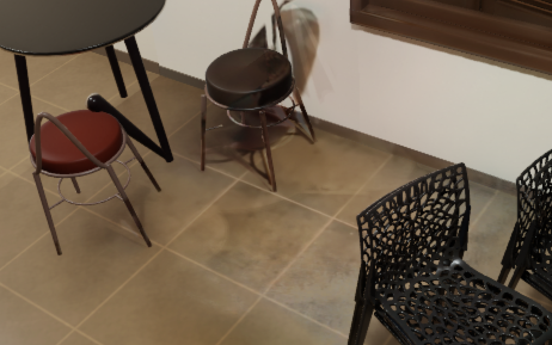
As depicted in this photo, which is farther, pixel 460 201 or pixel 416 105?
pixel 416 105

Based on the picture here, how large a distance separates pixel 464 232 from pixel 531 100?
866 millimetres

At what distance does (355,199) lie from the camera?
3.379m

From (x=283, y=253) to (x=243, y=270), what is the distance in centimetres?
18.1

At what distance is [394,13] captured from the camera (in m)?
3.181

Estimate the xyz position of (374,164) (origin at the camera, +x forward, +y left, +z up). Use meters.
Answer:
(3.558, -0.447, 0.038)

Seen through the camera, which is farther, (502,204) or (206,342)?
(502,204)

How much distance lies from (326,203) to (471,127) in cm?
68.2

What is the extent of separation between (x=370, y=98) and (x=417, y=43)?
0.400 meters

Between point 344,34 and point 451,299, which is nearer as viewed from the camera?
point 451,299

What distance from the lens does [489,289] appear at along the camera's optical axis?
7.679 ft

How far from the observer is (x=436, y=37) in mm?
3072

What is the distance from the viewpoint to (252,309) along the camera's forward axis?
2.942 metres

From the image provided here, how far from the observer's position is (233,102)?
328.7 centimetres

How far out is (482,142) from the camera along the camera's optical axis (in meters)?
3.267

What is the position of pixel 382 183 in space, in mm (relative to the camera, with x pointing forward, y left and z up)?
(3450, -470, -47)

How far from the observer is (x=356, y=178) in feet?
11.450
